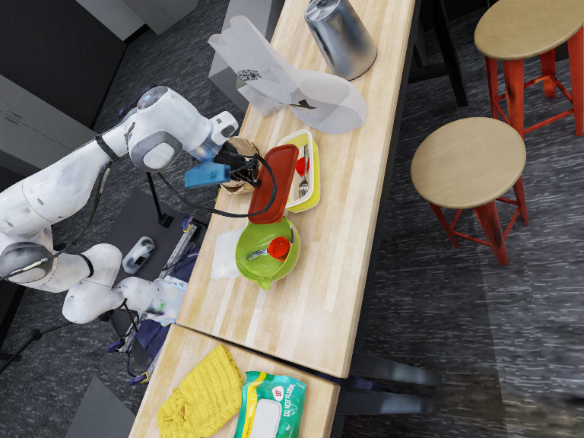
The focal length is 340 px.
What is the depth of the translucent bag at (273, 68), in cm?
88.3
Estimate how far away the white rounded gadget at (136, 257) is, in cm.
155.1
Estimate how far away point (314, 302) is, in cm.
82.9
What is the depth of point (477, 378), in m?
1.386
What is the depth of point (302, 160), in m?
1.040
